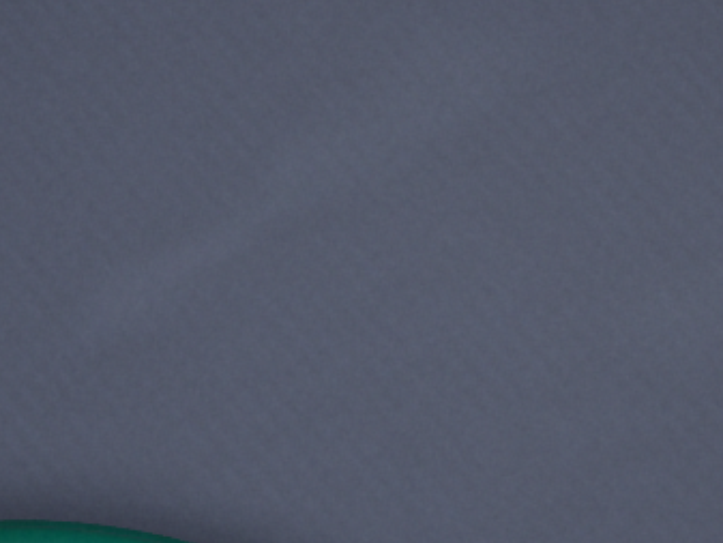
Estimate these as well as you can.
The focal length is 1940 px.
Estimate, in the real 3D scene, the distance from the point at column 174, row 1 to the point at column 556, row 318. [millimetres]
35 mm
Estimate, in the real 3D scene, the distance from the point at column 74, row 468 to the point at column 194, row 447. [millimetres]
8 mm
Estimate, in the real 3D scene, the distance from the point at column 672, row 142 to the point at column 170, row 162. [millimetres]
35 mm
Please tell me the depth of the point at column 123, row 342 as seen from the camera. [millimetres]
134 mm
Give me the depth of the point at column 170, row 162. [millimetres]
136 mm
